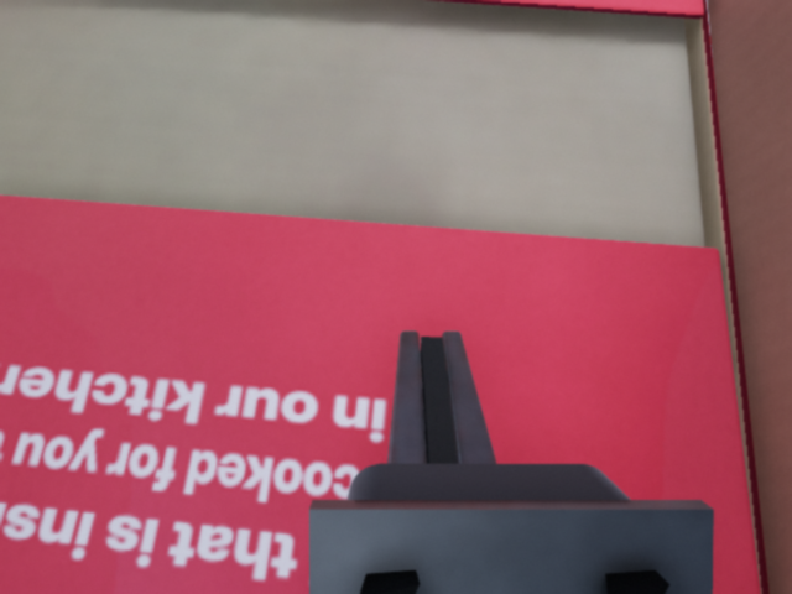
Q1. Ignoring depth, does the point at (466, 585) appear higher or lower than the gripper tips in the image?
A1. Lower.

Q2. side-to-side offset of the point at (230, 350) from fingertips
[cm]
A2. 5.4 centimeters left.

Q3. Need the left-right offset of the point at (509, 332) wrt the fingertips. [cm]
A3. 2.4 centimeters right.

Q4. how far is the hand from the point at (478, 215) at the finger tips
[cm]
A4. About 8.4 centimeters.

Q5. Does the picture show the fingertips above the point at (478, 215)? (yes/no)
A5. No.

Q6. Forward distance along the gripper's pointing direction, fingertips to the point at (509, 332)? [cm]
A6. About 3.8 centimeters.

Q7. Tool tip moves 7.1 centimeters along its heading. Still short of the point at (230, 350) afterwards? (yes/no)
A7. No.

